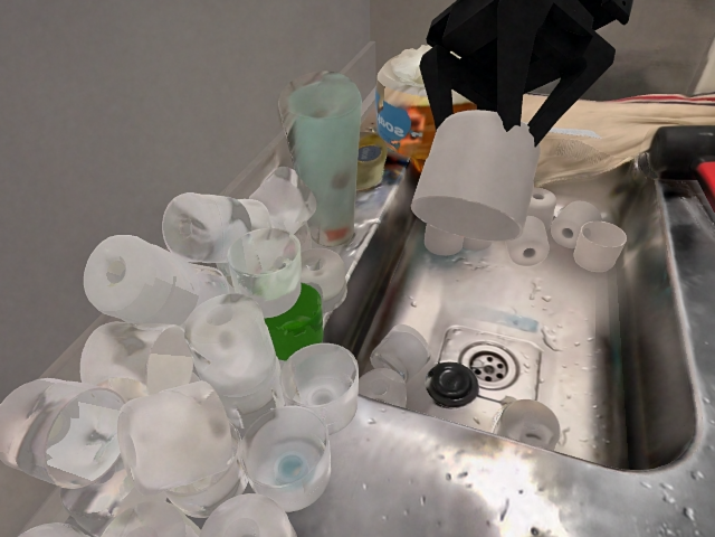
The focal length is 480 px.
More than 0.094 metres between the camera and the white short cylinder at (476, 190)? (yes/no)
Yes
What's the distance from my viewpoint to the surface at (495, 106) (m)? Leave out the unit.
0.303
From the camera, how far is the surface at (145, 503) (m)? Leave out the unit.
0.309
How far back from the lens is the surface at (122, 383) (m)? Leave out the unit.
0.322
